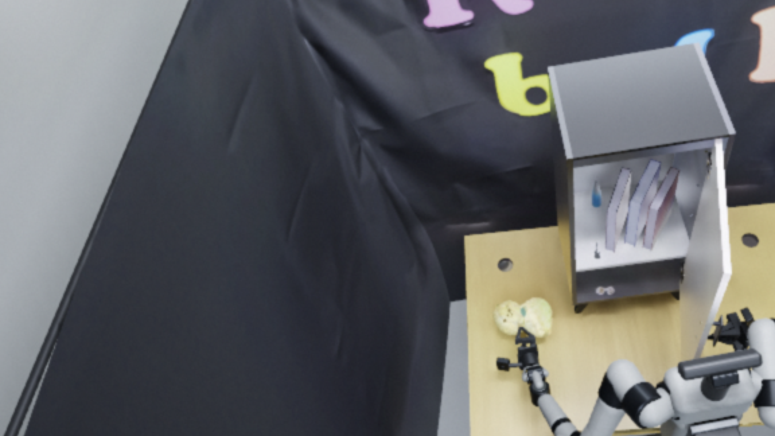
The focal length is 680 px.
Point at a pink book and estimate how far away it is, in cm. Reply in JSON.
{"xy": [665, 199], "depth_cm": 196.9}
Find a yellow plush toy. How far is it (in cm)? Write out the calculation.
Pixel: (511, 315)
Edges: (492, 317), (551, 317)
Size in pixels = 551 - 492 = 59 px
Actual size ≈ 20.4 cm
Distance = focal length × actual size / size in pixels = 680 × 20.4 / 59 = 235.1 cm
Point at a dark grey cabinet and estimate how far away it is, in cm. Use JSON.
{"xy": [588, 121], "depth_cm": 168.3}
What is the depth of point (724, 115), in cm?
163.2
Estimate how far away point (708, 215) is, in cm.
168.8
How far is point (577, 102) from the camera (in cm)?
172.3
